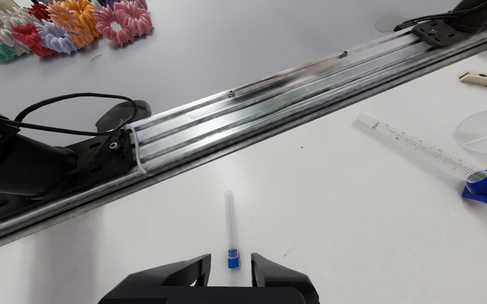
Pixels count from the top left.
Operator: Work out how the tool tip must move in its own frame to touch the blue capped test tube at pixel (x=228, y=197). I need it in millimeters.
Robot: Left by 9mm, up by 42mm and forward by 62mm.
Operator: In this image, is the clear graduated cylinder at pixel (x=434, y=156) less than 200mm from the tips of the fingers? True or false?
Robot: False.
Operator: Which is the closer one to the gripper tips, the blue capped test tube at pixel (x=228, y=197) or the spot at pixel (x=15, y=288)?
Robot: The blue capped test tube at pixel (x=228, y=197).
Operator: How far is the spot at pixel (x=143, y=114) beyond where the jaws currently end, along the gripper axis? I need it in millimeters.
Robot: 118mm.
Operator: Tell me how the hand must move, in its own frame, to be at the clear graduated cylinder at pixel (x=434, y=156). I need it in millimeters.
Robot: Right by 261mm, up by 95mm and forward by 56mm.
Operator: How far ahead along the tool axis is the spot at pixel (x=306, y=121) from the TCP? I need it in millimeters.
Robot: 129mm.
